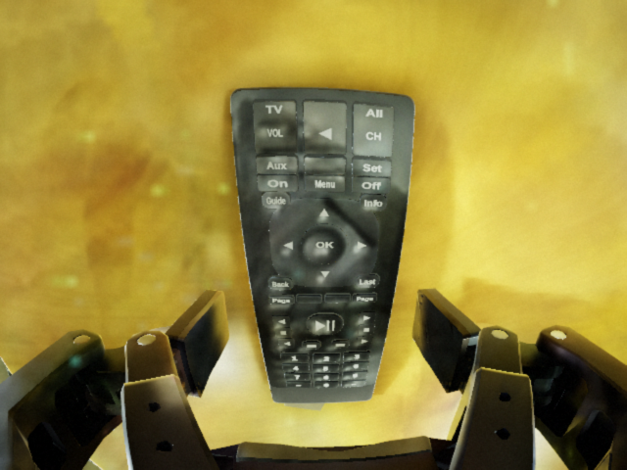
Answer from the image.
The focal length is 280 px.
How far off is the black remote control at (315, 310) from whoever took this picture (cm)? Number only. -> 11.0
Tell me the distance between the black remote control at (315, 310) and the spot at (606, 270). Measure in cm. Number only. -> 12.8
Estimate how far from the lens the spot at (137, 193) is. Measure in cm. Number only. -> 9.6
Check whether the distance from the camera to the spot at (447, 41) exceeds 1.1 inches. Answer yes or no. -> Yes.
